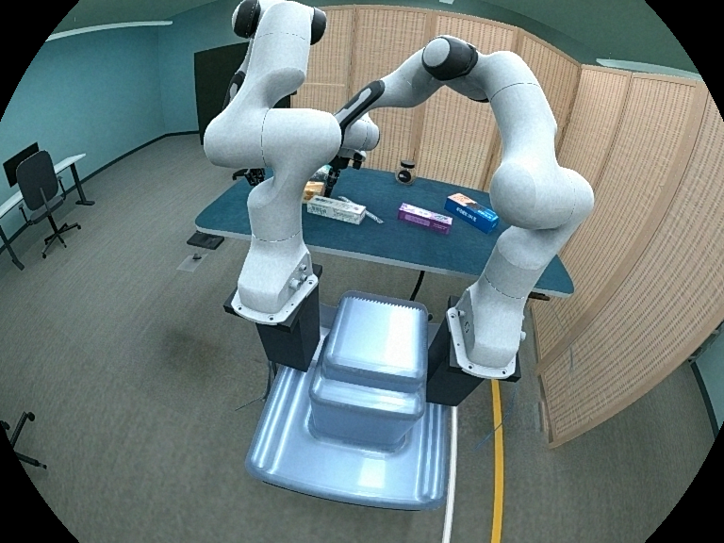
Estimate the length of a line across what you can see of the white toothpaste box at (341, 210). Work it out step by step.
Real size: about 20.1 cm
Edge pixels: (307, 202), (364, 216)
Size in pixels = sqrt((364 - 307)^2 + (216 - 202)^2) = 59 px
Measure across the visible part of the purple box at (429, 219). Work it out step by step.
Real size: about 18.5 cm
Edge pixels: (398, 210), (450, 226)
Size in pixels = sqrt((450 - 398)^2 + (226 - 210)^2) = 54 px
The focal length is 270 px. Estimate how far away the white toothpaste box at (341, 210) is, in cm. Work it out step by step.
Distance = focal length * real size / size in pixels = 270 * 20.1 / 59 = 92.0 cm
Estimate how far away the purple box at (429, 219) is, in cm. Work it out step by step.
Distance = focal length * real size / size in pixels = 270 * 18.5 / 54 = 92.5 cm
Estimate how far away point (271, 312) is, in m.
0.54
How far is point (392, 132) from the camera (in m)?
1.61
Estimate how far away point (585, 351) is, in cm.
93.1
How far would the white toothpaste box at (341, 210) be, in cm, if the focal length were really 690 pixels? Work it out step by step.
Distance = focal length * real size / size in pixels = 690 * 20.1 / 59 = 235.1 cm
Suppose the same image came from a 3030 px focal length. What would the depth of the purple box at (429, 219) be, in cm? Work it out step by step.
Distance = focal length * real size / size in pixels = 3030 * 18.5 / 54 = 1038.1 cm
